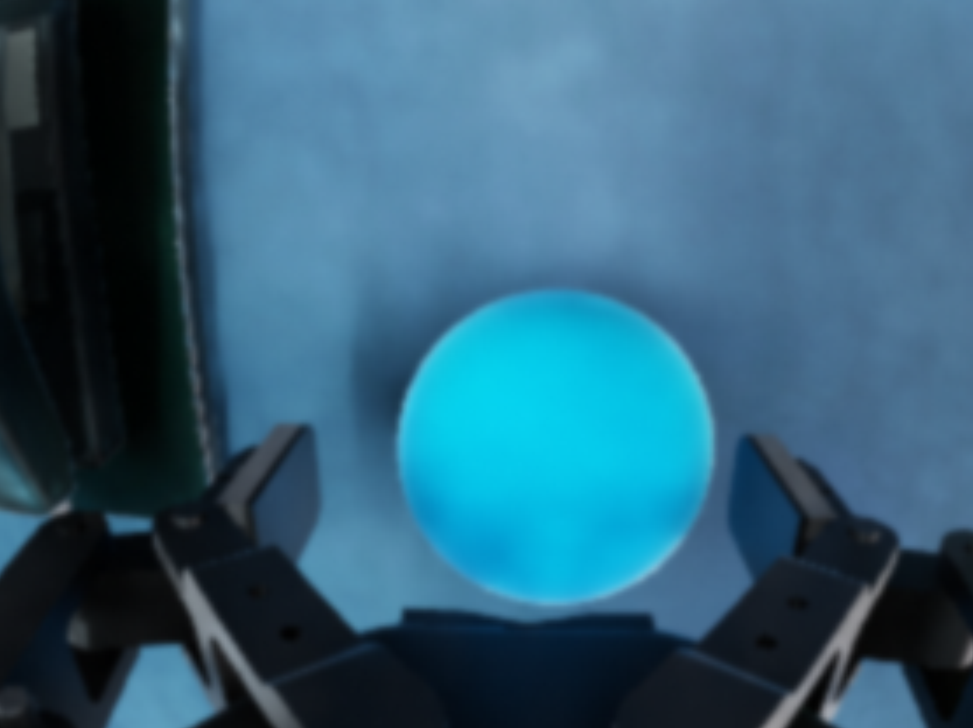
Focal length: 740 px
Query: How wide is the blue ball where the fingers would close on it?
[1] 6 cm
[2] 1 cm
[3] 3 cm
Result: 1
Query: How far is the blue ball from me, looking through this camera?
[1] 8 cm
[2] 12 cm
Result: 2
